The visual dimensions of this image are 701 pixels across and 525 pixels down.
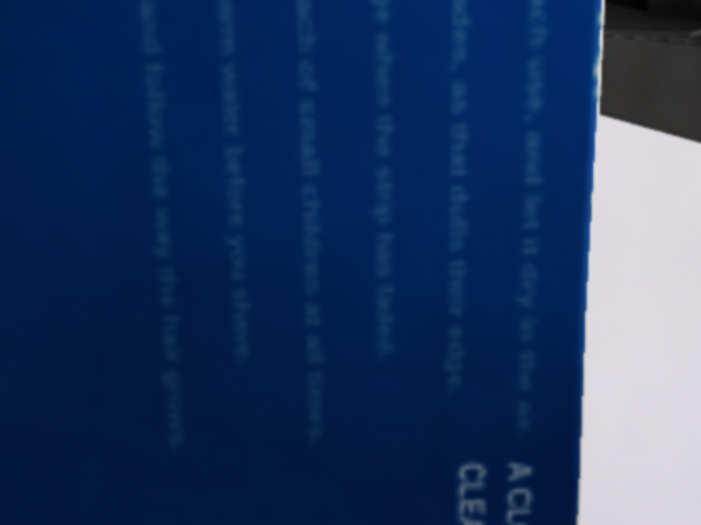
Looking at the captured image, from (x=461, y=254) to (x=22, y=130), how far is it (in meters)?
0.024

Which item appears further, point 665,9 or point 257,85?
point 665,9

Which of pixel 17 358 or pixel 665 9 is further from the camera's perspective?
pixel 665 9

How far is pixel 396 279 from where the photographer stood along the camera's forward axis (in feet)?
0.267

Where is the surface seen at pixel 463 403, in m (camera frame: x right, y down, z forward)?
(0.006, 0.008, 0.085)

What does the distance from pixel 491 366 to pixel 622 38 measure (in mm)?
201

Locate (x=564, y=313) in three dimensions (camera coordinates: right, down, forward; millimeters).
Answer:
(12, 3, 83)

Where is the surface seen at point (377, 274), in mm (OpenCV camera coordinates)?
(1, 1, 81)

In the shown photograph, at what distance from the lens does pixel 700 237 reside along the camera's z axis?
81.3 cm

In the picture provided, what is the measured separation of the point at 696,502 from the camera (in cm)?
79.7

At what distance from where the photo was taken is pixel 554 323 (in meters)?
0.083

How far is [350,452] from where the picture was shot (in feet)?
0.280

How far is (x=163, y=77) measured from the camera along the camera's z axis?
76 millimetres

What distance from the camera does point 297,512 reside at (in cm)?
8.7

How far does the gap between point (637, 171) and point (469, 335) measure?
764mm

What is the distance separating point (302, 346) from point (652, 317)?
0.753m

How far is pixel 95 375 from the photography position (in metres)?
0.082

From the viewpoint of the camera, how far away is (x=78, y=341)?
82 mm
